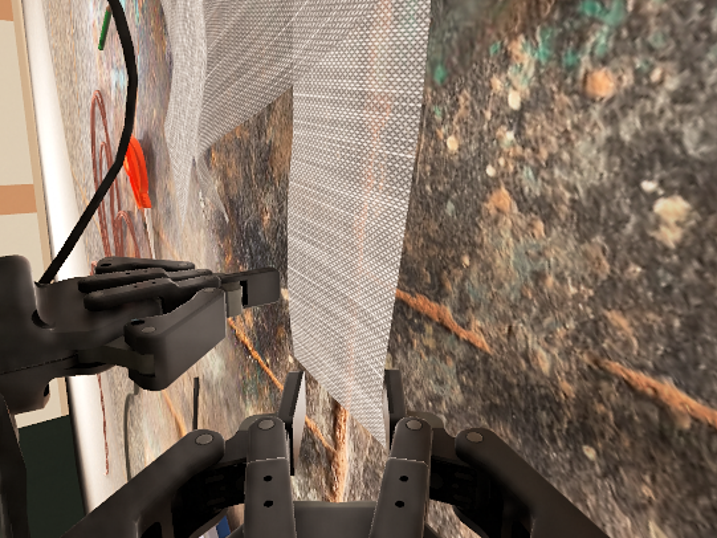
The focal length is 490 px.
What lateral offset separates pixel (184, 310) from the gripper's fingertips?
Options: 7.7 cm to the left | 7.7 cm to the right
7.7 cm to the left
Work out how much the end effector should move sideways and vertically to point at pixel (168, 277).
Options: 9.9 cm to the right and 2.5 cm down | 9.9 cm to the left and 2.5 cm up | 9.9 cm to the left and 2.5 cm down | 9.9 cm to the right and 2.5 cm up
9.9 cm to the left and 2.5 cm up
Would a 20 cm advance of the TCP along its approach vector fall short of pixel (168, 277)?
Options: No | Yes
No
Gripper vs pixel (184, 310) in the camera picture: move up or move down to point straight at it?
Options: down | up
up
